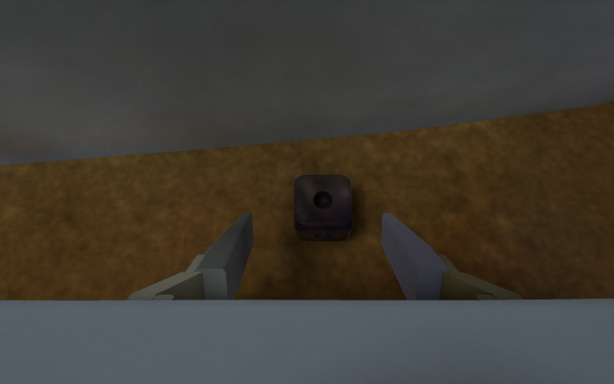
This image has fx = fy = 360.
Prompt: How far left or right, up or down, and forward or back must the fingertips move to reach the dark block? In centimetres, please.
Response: 0.5 centimeters right, 0.3 centimeters up, 3.7 centimeters forward.

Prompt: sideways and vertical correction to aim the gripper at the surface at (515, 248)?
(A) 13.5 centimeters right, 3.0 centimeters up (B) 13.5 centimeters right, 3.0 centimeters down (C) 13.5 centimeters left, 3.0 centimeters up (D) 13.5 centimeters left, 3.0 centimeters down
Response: B

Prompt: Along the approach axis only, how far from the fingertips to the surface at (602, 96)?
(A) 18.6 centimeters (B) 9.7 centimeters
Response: B

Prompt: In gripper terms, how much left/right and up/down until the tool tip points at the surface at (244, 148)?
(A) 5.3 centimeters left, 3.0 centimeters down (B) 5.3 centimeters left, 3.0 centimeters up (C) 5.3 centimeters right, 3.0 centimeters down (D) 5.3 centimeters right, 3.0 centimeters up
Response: B

